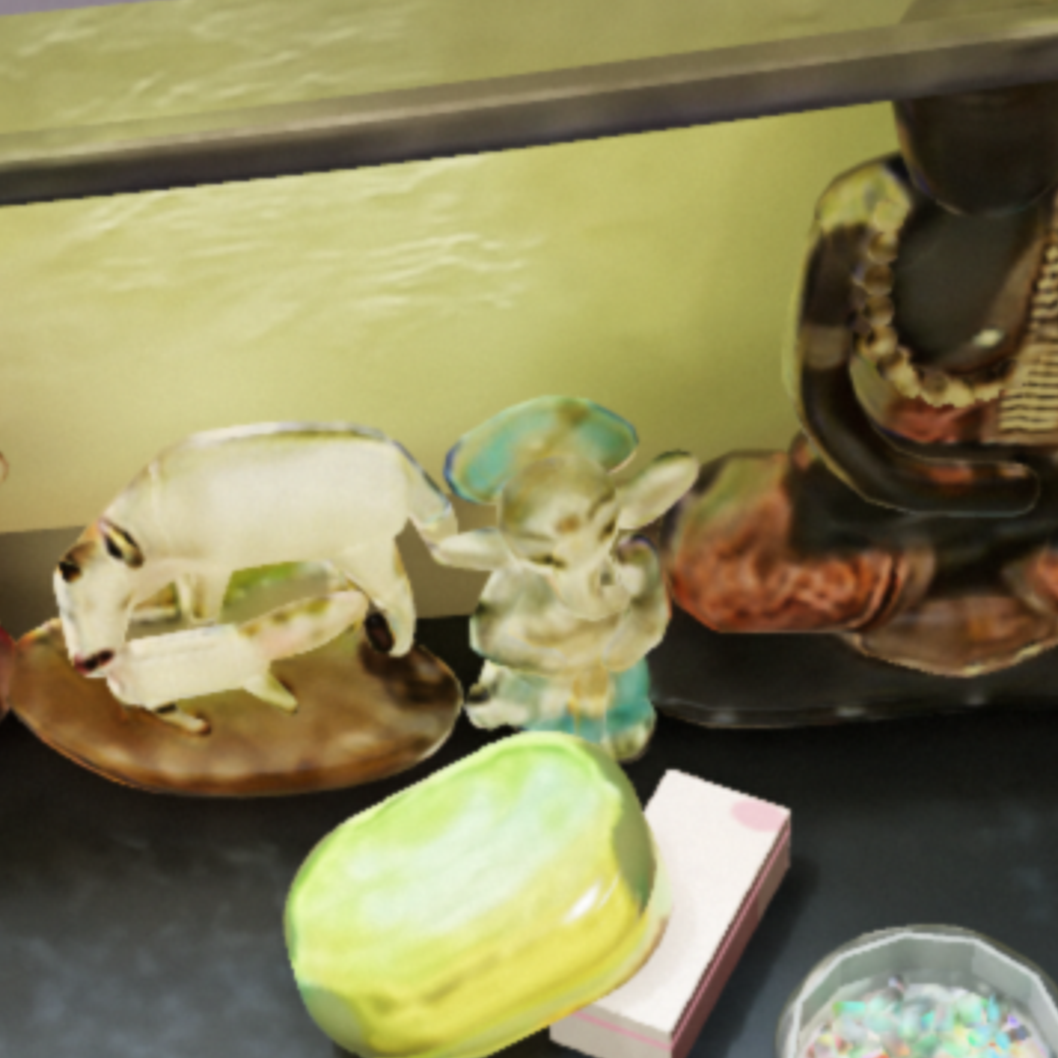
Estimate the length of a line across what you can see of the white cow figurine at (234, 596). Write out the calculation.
Physical size ≈ 10.8 cm
Edge pixels: (234, 425), (234, 795)
Apparent size = 795 - 425 = 370 px
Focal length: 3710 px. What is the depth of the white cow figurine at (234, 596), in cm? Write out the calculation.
Depth = focal length × physical size / apparent size = 3710 × 10.8 / 370 = 108.3 cm
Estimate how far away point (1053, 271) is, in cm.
94.8
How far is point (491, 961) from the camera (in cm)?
96.7
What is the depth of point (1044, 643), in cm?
102.2
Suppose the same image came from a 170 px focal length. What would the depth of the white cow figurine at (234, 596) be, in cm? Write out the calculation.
Depth = focal length × physical size / apparent size = 170 × 10.8 / 370 = 5.0 cm
